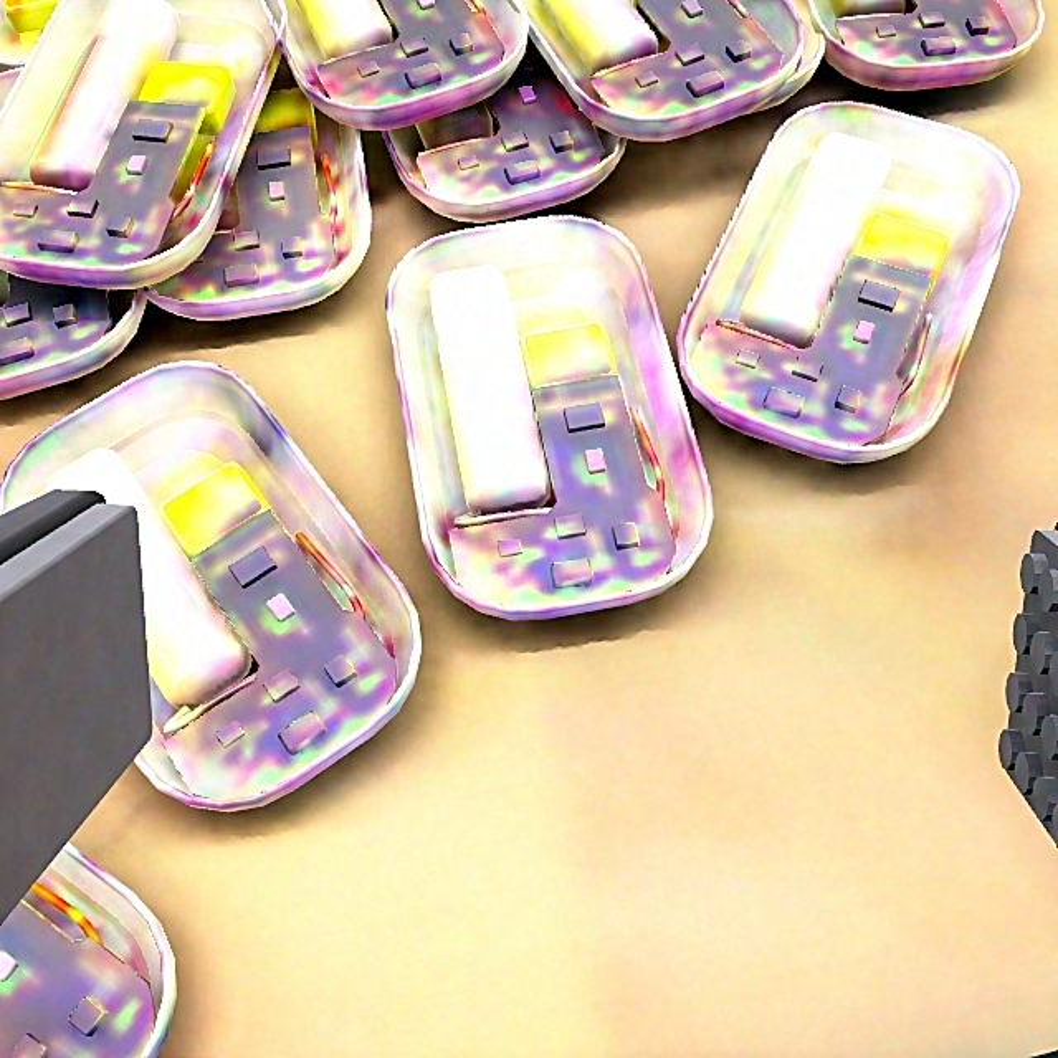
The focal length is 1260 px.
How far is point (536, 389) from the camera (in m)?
0.234
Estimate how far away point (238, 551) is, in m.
0.219
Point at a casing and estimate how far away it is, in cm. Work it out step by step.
Location: (830, 207)
Edge pixels: (722, 235), (975, 325)
Size in the image = √((975 − 722)² + (325 − 235)²) = 269 px
Actual size ≈ 5.1 cm
Depth = focal length × actual size / size in the image = 1260 × 5.1 / 269 = 23.9 cm
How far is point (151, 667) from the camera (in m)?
0.211
